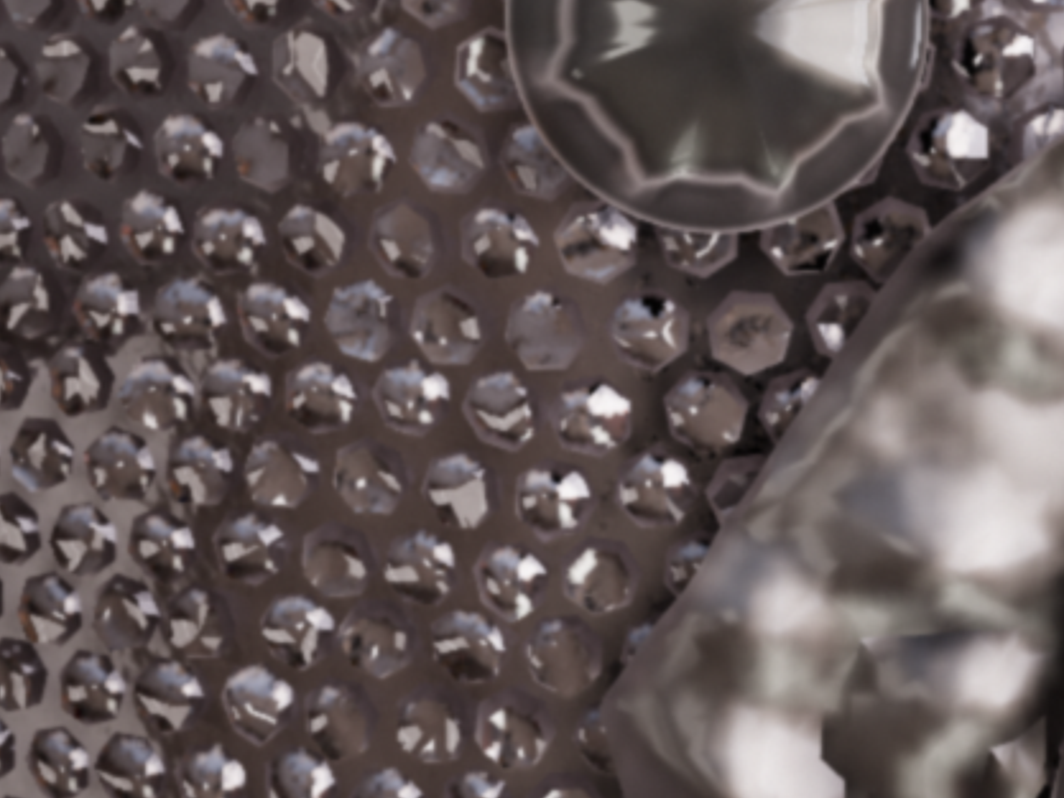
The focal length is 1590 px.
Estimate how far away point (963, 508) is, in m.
0.184
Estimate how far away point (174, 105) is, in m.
0.211
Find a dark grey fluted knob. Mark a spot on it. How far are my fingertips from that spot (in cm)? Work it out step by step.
Where the fingertips would meet: at (720, 266), depth ≈ 7.8 cm
Dark grey fluted knob: at (687, 11), depth ≈ 15.1 cm
Forward = object depth - fingertip depth = 15.1 - 7.8 = 7.3 cm
Right of the fingertips ≈ -0.4 cm
Down from the fingertips ≈ -2.6 cm
Straight-line distance = √(forward² + right² + down²) = √(7.3² + (-0.4)² + (-2.6)²) = 7.8 cm
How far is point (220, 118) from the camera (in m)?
0.208
